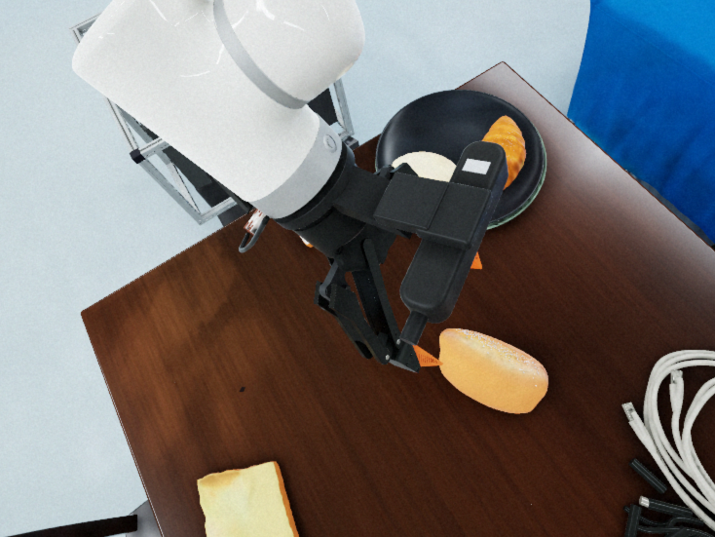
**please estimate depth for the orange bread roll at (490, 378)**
0.521 meters

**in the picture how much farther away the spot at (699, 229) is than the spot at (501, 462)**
0.826 meters

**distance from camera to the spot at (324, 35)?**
0.237 meters

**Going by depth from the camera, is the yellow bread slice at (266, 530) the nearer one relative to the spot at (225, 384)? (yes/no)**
yes

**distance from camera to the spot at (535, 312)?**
0.601 meters

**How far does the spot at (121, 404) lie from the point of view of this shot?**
0.636 meters

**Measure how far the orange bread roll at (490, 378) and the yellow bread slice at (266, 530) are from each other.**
0.316 meters

